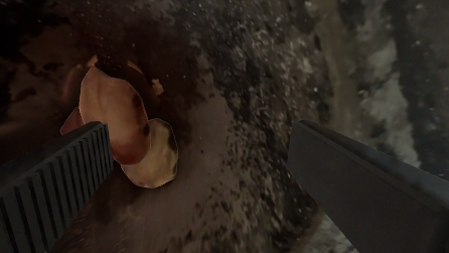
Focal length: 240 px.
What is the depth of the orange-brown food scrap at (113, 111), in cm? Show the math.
Actual span: about 12.5 cm
Edge pixels: (84, 77), (148, 152)
Span in pixels = sqrt((148 - 84)^2 + (152 - 77)^2) = 99 px
Depth = focal length * actual span / span in pixels = 240 * 12.5 / 99 = 30.3 cm
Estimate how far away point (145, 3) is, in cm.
26.0
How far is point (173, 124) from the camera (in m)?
0.357
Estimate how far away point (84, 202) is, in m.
0.080
